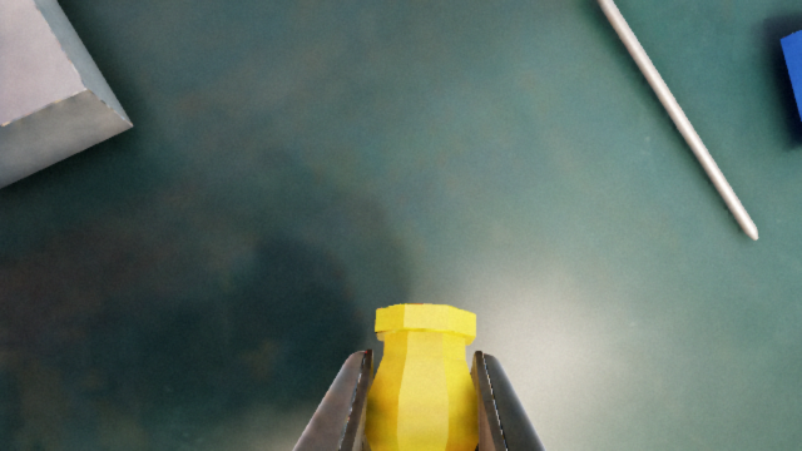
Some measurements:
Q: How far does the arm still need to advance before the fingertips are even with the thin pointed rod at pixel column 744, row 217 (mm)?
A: about 82 mm
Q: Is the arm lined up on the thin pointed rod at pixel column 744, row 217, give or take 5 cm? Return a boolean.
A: false
